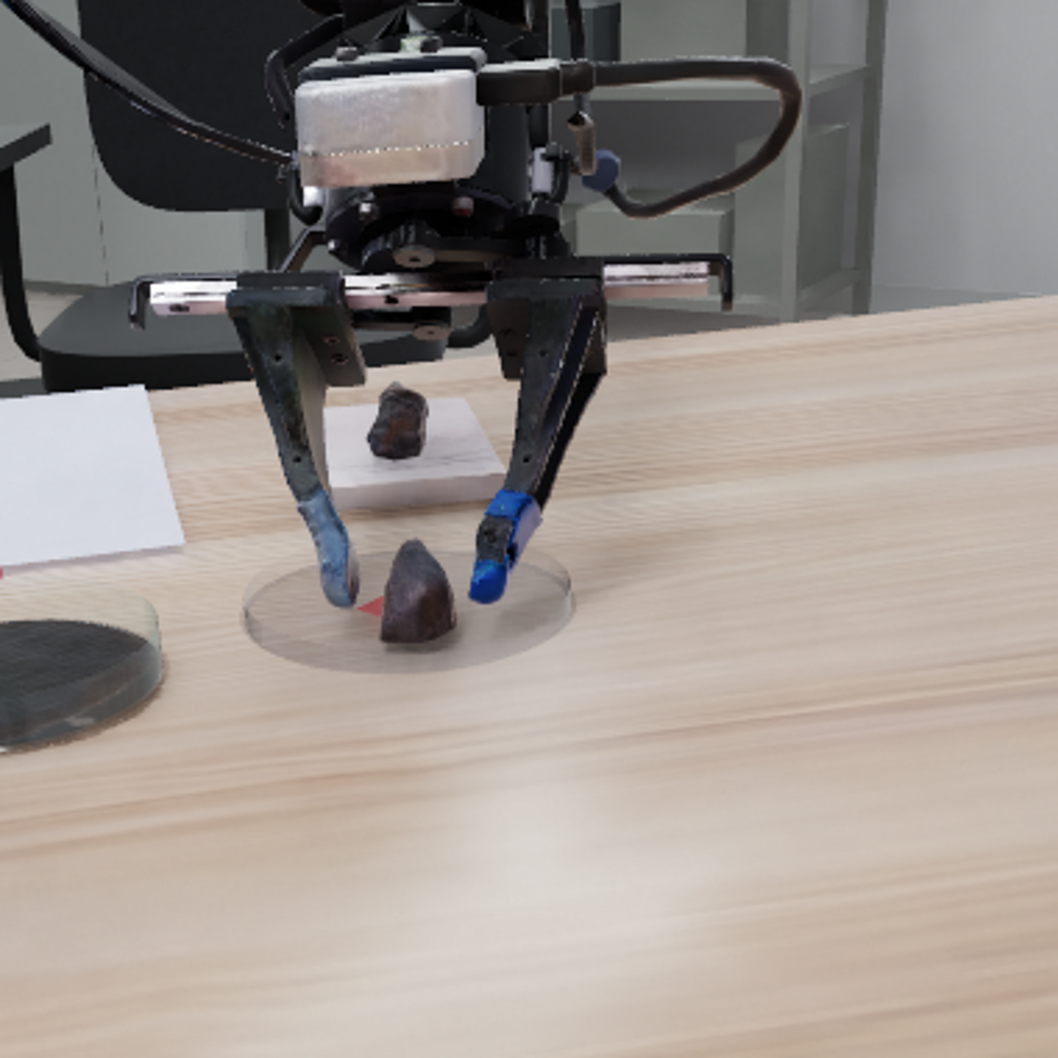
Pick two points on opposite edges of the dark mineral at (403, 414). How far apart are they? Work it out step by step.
Real span ≈ 2.5 cm
Endpoints: (389, 458), (412, 390)
Span in pixels = √((412 − 389)² + (458 − 390)²) = 72 px
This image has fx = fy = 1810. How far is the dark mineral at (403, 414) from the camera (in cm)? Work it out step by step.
Depth = focal length × real span ÷ span in pixels = 1810 × 2.5 ÷ 72 = 62.8 cm
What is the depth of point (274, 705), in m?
0.462
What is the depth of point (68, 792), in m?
0.425
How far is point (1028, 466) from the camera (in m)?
0.595
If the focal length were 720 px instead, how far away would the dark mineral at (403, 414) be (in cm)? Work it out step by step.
Depth = focal length × real span ÷ span in pixels = 720 × 2.5 ÷ 72 = 25.0 cm
